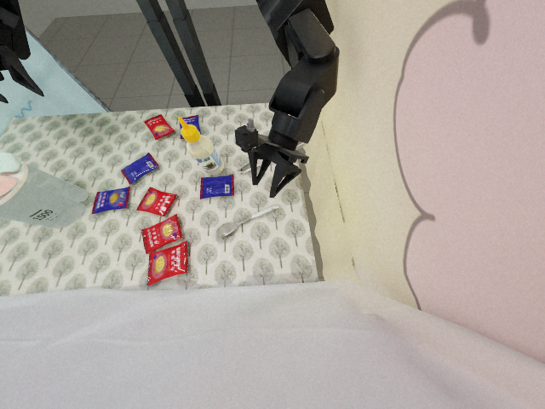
From where the picture was taken, the divided jar located at (x=40, y=197) is about 38.0 cm away.
Given the white glue bottle located at (x=200, y=153) and the surface at (x=99, y=400), the farther one from the lens is the white glue bottle located at (x=200, y=153).
The segment joining the red cookie packet located at (x=170, y=233) and the metal spoon located at (x=226, y=229) has a length of 14.1 cm.
In the real scene, the white glue bottle located at (x=200, y=153) and the blue cookie packet located at (x=115, y=202) are separated by 28.9 cm, point to point.
As for the red cookie packet located at (x=170, y=233) and the surface at (x=41, y=370), the farther away is the red cookie packet located at (x=170, y=233).
The metal spoon located at (x=226, y=229) lies at roughly 43.9 cm from the camera.
